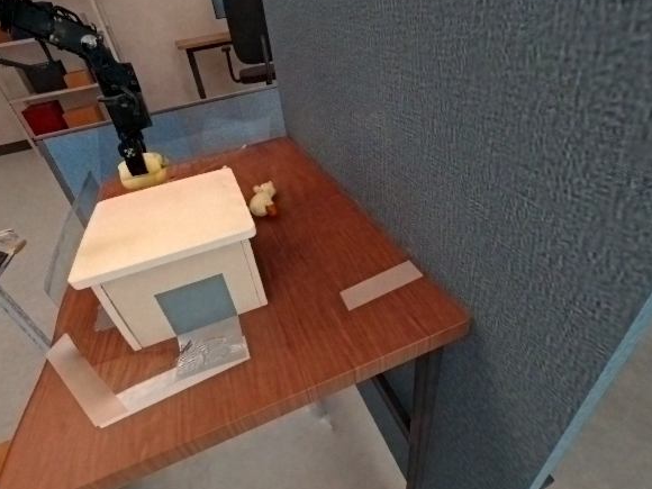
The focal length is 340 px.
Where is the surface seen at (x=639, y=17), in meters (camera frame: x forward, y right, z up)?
(0.148, 0.131, 0.096)

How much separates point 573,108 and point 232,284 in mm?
287

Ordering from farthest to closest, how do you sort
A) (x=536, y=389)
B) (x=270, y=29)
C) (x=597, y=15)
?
(x=270, y=29), (x=536, y=389), (x=597, y=15)

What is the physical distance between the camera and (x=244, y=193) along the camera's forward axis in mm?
568

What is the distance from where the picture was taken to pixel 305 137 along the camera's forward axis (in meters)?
0.651

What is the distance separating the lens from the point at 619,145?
171 millimetres

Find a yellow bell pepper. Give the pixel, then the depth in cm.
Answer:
(159,171), 50.0 cm

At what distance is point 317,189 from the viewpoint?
55.2 cm

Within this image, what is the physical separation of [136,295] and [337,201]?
11.99 inches

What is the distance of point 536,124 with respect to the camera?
206 mm

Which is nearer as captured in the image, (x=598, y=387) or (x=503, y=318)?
(x=598, y=387)

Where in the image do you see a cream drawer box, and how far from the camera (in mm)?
[189, 227], 305 mm

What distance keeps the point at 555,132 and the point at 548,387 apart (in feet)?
0.621

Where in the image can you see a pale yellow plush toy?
(256, 206)

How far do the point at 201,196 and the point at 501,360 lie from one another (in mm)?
325

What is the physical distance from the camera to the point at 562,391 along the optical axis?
25.8cm

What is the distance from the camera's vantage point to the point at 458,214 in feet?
0.988

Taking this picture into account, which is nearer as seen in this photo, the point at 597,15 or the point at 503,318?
the point at 597,15

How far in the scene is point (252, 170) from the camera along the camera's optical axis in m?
0.641

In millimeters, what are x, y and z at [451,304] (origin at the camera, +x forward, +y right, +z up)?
(338, 119, -57)
